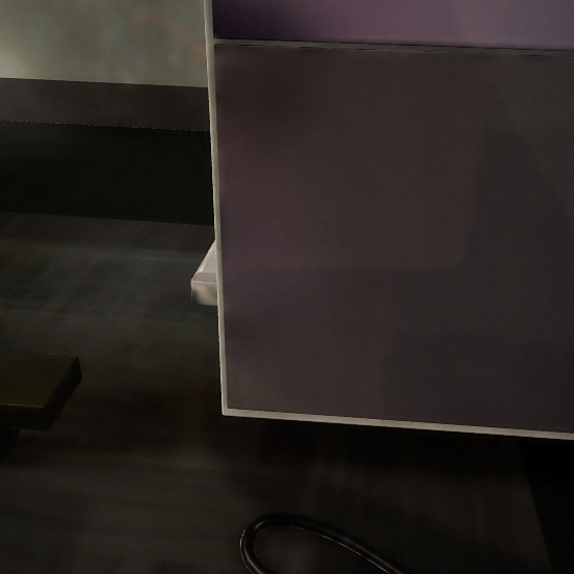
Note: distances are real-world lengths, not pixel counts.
* **the spot at pixel <292, 101> / the spot at pixel <104, 188> distance:** 0.817 m
* **straight-line distance the spot at pixel <20, 16> to the spot at pixel <274, 450>:** 1.256 m
* **the spot at pixel <462, 181> to the spot at pixel <131, 21> straight line:** 1.187 m
* **the spot at pixel <279, 223> depth from viewpoint:** 0.440 m
* **camera-to-spot at pixel <131, 21> distance:** 1.389 m
